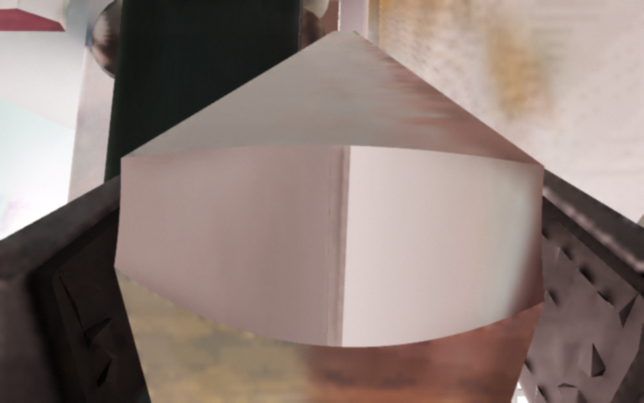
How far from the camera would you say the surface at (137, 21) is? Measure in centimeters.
21.5
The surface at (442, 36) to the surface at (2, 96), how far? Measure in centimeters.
116.7
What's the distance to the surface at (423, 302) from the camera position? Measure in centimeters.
3.6
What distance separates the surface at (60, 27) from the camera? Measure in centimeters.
46.3
